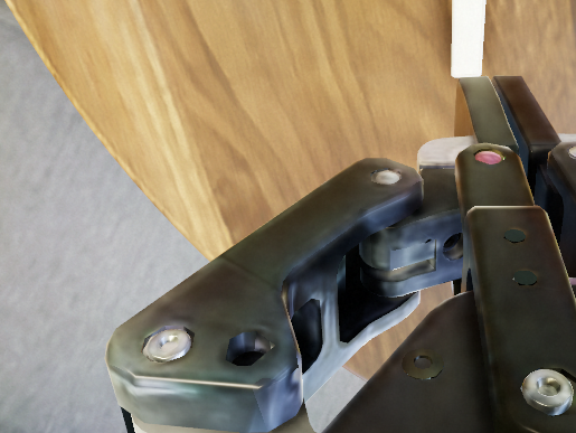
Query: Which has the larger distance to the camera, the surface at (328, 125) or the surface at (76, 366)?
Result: The surface at (76, 366).
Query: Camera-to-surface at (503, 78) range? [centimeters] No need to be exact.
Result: 16 centimetres.
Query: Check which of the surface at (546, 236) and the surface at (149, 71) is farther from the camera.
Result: The surface at (149, 71).
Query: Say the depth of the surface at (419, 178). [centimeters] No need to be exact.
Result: 12 centimetres.
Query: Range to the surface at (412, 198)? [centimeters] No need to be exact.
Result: 12 centimetres.
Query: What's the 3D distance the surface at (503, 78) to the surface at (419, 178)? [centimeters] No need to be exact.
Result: 5 centimetres.
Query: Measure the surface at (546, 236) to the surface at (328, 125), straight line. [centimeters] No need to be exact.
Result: 17 centimetres.
